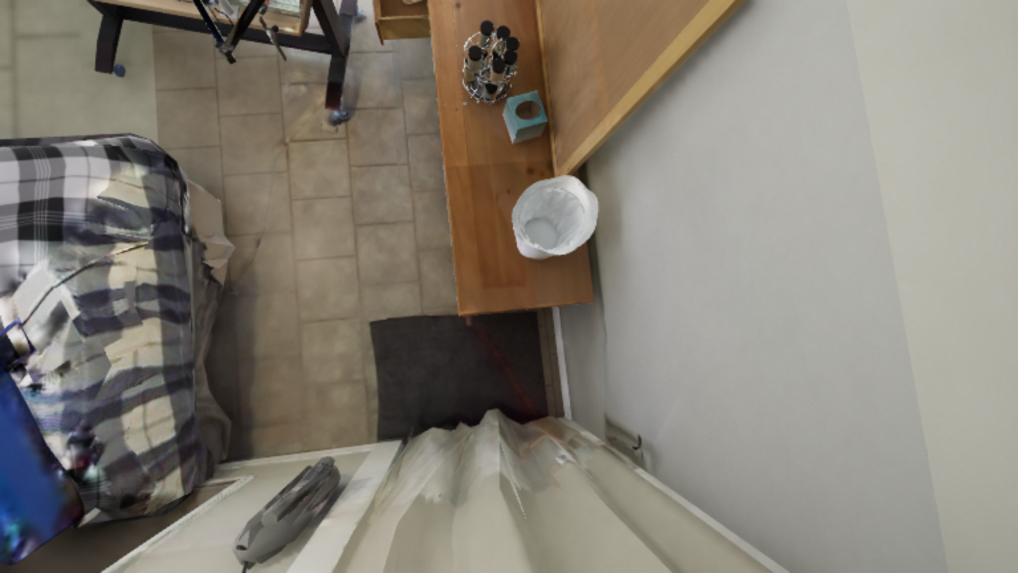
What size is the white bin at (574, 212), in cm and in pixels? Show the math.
Real span ~ 25.6 cm
Endpoints: (513, 225), (597, 207)
Apparent span = sqrt((597 - 513)**2 + (225 - 207)**2) = 86 px
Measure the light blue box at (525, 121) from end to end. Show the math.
Real span ~ 15.1 cm
Endpoints: (517, 95), (531, 137)
Apparent span = sqrt((531 - 517)**2 + (137 - 95)**2) = 44 px
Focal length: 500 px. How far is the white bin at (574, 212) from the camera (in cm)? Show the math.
Depth = focal length * real span / apparent span = 500 * 25.6 / 86 = 148.8 cm
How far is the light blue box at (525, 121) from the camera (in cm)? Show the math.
Depth = focal length * real span / apparent span = 500 * 15.1 / 44 = 171.6 cm
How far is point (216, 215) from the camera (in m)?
2.46
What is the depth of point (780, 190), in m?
0.82
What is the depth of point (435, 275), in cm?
259.2
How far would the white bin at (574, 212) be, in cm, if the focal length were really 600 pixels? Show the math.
Depth = focal length * real span / apparent span = 600 * 25.6 / 86 = 178.6 cm
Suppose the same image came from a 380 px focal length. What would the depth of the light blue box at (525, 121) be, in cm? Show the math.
Depth = focal length * real span / apparent span = 380 * 15.1 / 44 = 130.4 cm
